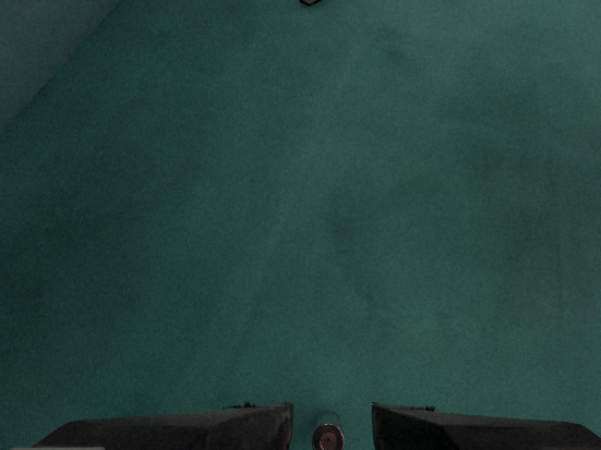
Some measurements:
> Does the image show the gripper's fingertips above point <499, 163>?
No.
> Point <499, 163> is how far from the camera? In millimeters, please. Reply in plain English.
Roughly 238mm from the viewpoint.
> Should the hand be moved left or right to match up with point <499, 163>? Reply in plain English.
Right.
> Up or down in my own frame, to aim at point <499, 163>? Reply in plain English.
Needs to go up.
